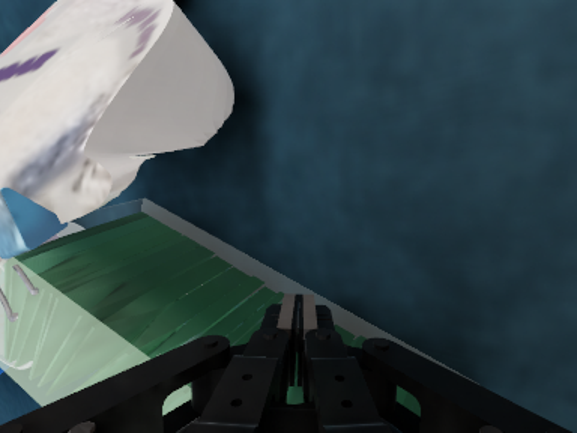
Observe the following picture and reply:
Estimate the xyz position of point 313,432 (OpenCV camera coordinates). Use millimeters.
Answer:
(6, 46, 72)

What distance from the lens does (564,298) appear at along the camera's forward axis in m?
0.142

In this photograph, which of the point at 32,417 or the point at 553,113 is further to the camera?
the point at 553,113

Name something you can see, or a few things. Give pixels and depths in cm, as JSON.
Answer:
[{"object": "white bag", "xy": [32, 130], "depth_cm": 12.4}]

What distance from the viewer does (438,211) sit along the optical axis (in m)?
0.159

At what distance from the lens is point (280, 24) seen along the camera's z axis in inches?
6.86

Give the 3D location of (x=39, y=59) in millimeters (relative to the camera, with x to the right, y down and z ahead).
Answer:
(-95, -61, 139)

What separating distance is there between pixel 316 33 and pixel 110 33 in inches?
3.53

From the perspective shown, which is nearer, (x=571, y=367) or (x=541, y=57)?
(x=541, y=57)

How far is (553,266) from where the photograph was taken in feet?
0.462

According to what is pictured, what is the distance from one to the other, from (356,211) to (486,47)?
9.3 cm

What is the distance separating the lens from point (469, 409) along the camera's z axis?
7.6 cm

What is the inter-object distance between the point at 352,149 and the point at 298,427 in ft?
0.429

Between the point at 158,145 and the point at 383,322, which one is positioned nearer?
the point at 158,145

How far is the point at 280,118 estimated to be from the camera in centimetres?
18.7

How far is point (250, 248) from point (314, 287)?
49mm

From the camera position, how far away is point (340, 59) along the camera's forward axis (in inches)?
6.45

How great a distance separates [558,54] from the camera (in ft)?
0.403
